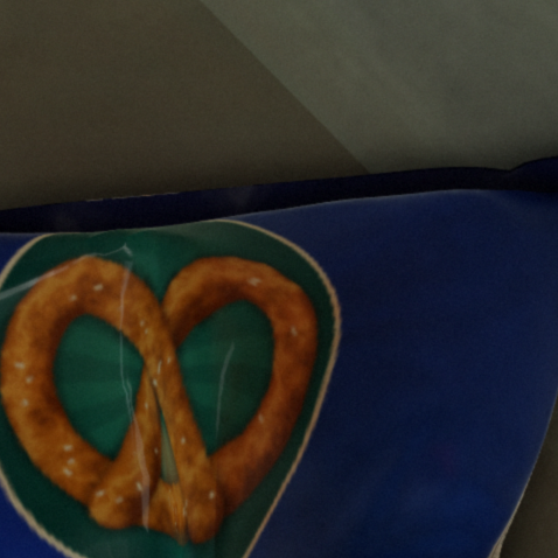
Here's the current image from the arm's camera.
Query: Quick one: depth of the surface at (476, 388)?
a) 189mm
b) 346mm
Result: a
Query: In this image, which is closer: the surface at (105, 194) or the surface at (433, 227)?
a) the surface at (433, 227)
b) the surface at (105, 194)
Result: a
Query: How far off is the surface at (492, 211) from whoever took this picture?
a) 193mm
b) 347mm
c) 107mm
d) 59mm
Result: a
